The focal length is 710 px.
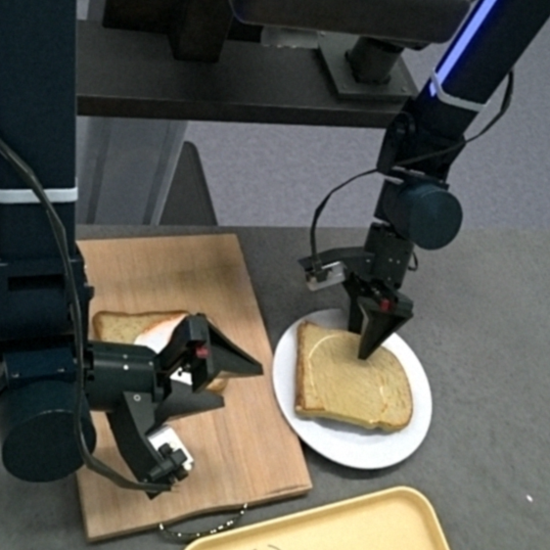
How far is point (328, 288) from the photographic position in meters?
0.927

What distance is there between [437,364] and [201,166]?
99.1cm

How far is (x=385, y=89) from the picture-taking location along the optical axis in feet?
3.207

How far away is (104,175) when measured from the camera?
128.4 cm

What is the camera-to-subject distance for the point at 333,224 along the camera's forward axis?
82.97 inches

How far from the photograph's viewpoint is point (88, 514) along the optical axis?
2.186 feet

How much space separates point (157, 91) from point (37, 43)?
435 millimetres

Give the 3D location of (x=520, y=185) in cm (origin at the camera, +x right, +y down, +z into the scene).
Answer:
(87.3, -31.9, 250.2)

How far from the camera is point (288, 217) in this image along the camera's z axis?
6.777ft

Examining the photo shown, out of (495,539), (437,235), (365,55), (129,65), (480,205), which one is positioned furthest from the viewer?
(480,205)

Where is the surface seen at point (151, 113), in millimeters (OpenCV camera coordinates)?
(-149, -196, 867)

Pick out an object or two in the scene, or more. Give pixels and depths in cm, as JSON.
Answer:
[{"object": "bread slice", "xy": [355, 396], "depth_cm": 81.0}]

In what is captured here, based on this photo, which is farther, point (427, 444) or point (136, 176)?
point (136, 176)

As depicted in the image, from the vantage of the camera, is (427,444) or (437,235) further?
(427,444)

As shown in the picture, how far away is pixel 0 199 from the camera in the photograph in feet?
1.513

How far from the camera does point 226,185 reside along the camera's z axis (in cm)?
205.9

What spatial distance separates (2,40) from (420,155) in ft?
1.531

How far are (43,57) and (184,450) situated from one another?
30.7 centimetres
